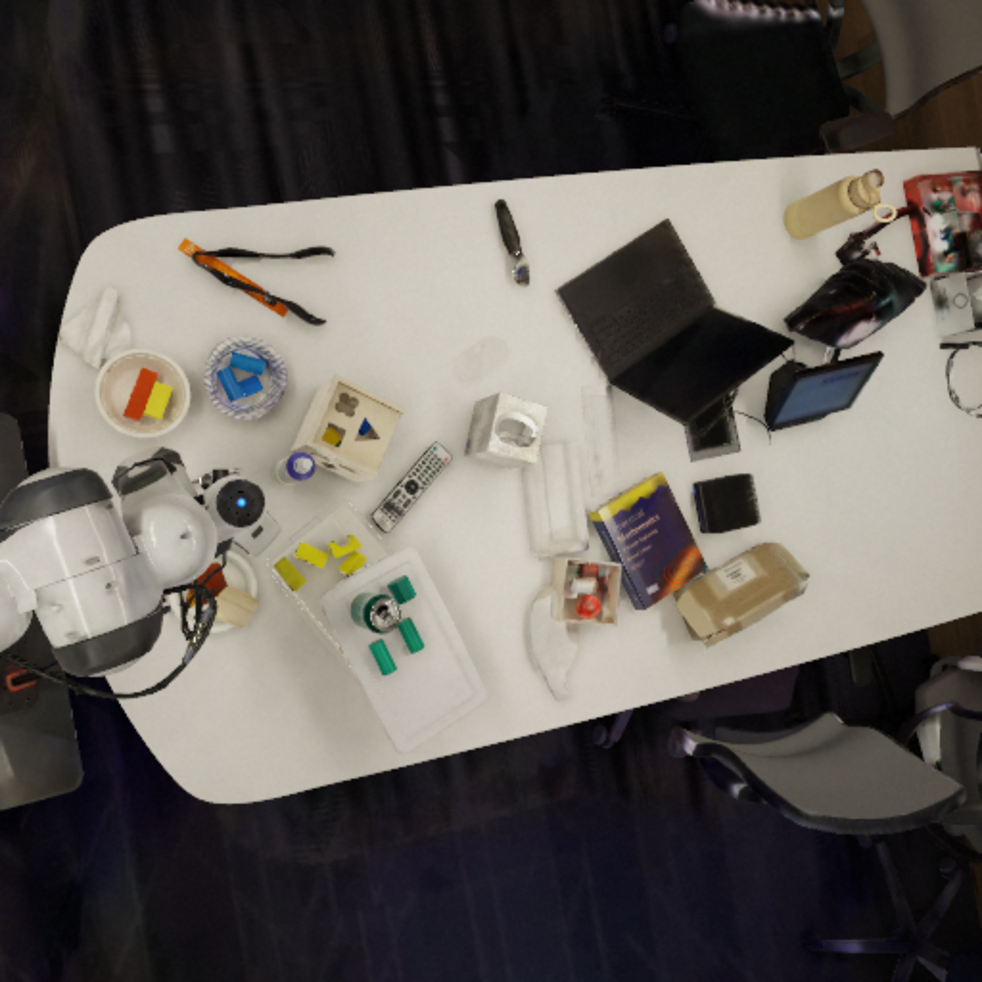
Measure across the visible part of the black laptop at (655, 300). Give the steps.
Real size ≈ 40.9 cm
Opposite edges: (616, 249), (727, 395)
Size in the image = √((727 - 616)² + (395 - 249)²) = 183 px
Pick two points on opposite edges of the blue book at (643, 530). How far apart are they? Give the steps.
Real size ≈ 24.2 cm
Opposite edges: (624, 491), (673, 590)
Size in the image = √((673 - 624)² + (590 - 491)²) = 110 px
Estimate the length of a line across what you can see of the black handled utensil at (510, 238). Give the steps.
Real size ≈ 18.8 cm
Opposite edges: (499, 199), (525, 287)
Size in the image = √((525 - 499)² + (287 - 199)²) = 92 px
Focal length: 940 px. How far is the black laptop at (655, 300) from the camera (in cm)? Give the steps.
Distance = focal length · real size / size in the image = 940 · 40.9 / 183 = 210.1 cm
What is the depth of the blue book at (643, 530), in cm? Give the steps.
Distance = focal length · real size / size in the image = 940 · 24.2 / 110 = 206.8 cm
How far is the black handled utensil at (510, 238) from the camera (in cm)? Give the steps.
Distance = focal length · real size / size in the image = 940 · 18.8 / 92 = 192.1 cm
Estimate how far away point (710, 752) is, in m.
2.134
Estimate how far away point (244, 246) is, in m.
1.759
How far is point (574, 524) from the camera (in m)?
1.965
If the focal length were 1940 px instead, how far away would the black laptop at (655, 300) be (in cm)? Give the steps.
Distance = focal length · real size / size in the image = 1940 · 40.9 / 183 = 433.6 cm
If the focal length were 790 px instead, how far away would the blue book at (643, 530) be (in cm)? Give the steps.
Distance = focal length · real size / size in the image = 790 · 24.2 / 110 = 173.8 cm
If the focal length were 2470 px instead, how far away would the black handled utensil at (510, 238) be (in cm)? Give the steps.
Distance = focal length · real size / size in the image = 2470 · 18.8 / 92 = 504.7 cm
